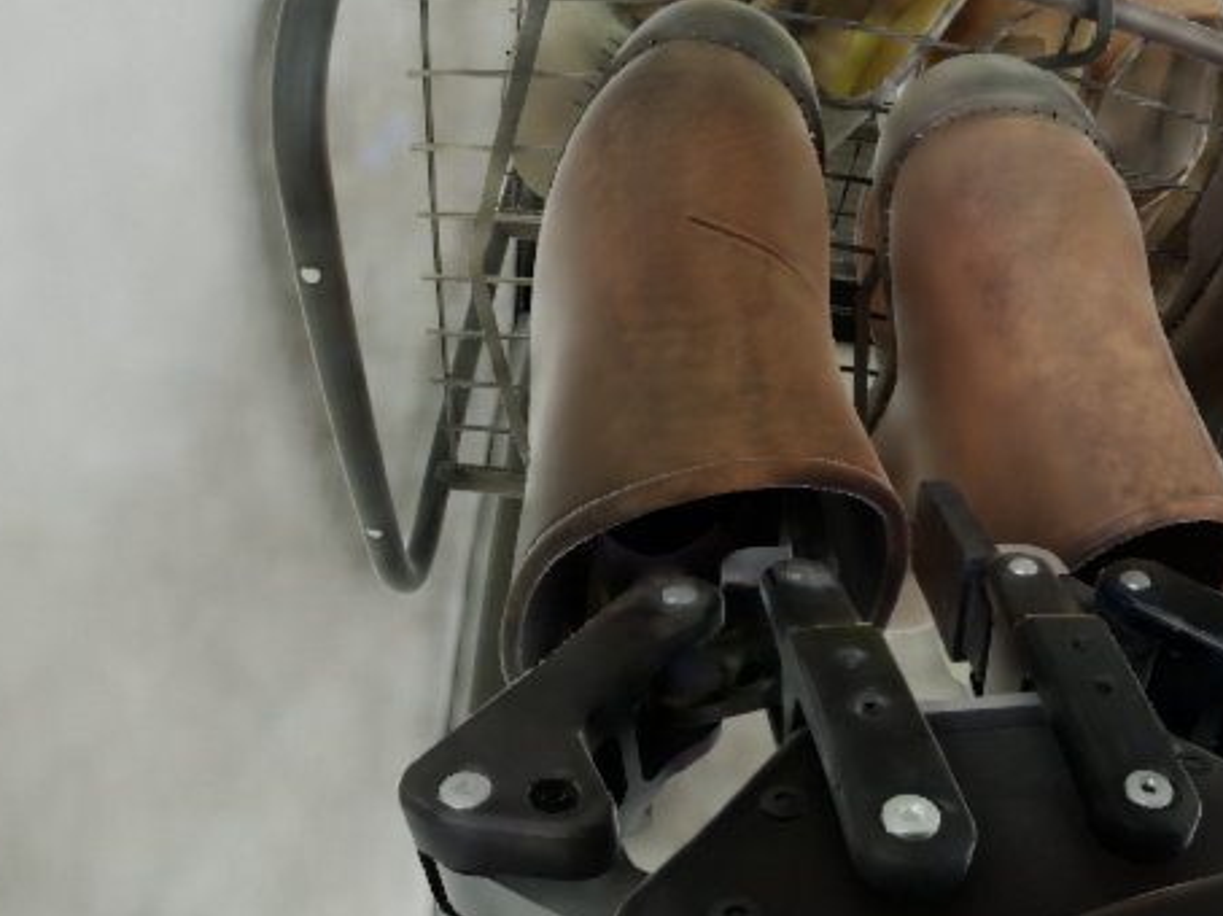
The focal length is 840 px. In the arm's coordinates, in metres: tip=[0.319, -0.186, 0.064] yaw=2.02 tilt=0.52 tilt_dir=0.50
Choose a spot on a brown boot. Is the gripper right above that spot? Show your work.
Brown boot: pixel (650, 181)
Going straight down, the gripper lands at: (857, 483)
Gap right in the picture ≈ -0.044 m
Gap up in the picture ≈ 0.052 m
Picture right, in the arm's axes = (cos(yaw), sin(yaw)) = (cos(2.02), sin(2.02)) = (-0.434, 0.901)
Picture up, in the arm's axes = (-sin(yaw), cos(yaw)) = (-0.901, -0.434)
Move = gap right * picture right + gap up * picture up = -0.044 * (-0.434, 0.901) + 0.052 * (-0.901, -0.434) = (-0.028, -0.062) m
Goal = tip + move = (0.319, -0.186) + (-0.028, -0.062) = (0.291, -0.248) m
Distance to move = sqrt((-0.028)^2 + (-0.062)^2) = 0.068 m
Lined up (within 0.02 m)? 0.068 >= 0.02, so no
